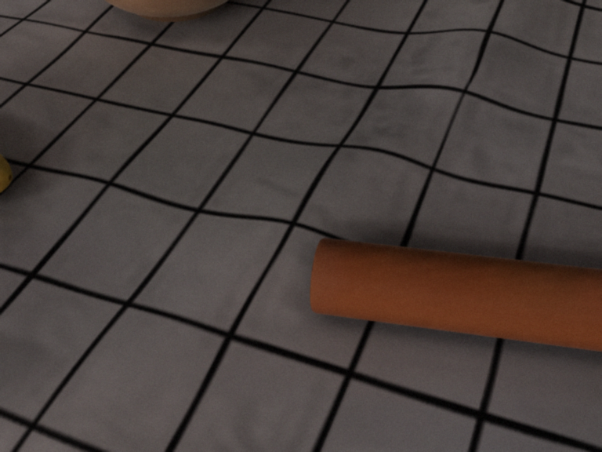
[request] What's the camera depth reading for the brown wooden stick at 389,292?
[A] 20.3 centimeters
[B] 43.4 centimeters
[reply] [A] 20.3 centimeters
[request] Which of these is closer to the viewer: the spot at 278,372 or the spot at 565,31?
[A] the spot at 278,372
[B] the spot at 565,31
[reply] [A] the spot at 278,372
[request] Guess how far the spot at 95,382 is from the lens.
[A] 20.7 centimeters
[B] 13.7 centimeters
[C] 31.2 centimeters
[D] 47.1 centimeters
[reply] [A] 20.7 centimeters
[request] What's the distance from my viewpoint to the spot at 268,272?
[A] 11.6 centimeters
[B] 23.2 centimeters
[reply] [B] 23.2 centimeters
[request] Given 8 centimeters, is the spot at 224,411 nearer the camera than that?
[A] Yes
[B] No
[reply] [B] No
[request] Is the spot at 55,180 farther from the camera than the spot at 183,271?
[A] Yes
[B] No
[reply] [A] Yes
